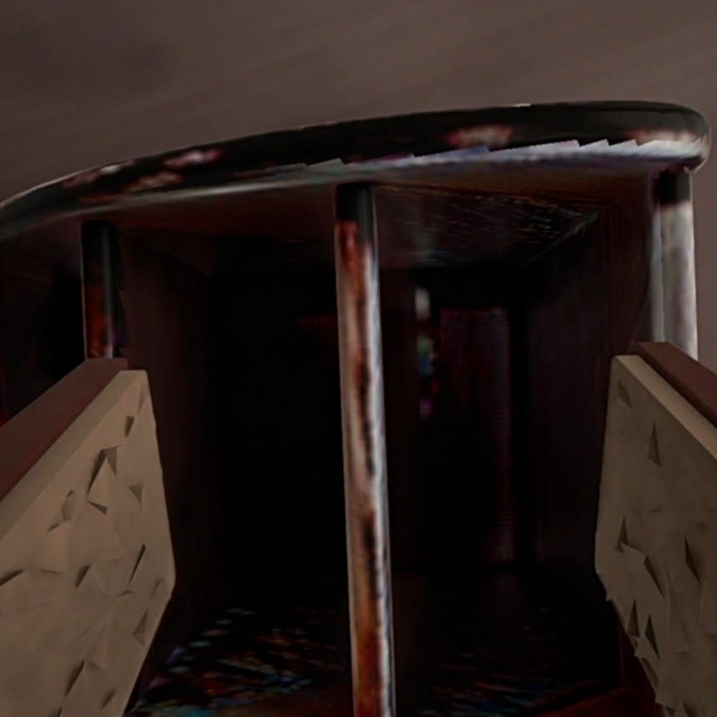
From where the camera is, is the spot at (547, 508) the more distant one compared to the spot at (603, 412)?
yes

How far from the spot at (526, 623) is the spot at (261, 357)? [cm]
10.2 cm

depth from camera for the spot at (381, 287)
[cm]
21.6 cm

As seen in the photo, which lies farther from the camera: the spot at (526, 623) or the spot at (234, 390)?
the spot at (234, 390)

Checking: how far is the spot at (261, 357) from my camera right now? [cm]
21.7 cm

